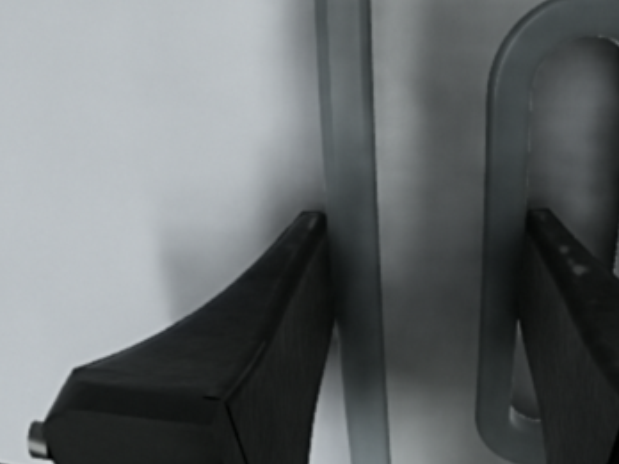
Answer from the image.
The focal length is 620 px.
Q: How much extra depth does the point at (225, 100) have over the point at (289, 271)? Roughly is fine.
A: 2cm
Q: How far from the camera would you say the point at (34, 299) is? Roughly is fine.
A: 16cm
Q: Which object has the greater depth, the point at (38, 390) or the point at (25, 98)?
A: The point at (38, 390)
